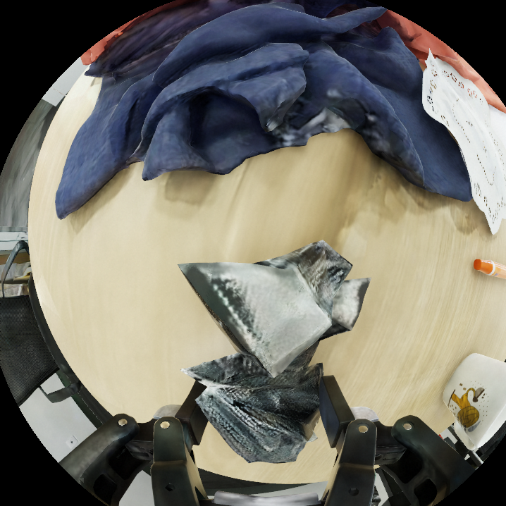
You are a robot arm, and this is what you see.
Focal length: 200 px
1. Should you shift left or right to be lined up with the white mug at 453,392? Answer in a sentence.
For the white mug, it's right.
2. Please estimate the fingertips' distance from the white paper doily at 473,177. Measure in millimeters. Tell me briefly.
Around 247 mm to the white paper doily.
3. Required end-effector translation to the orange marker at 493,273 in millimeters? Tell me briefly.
Roughly 236 mm right, 63 mm up and 14 mm forward.
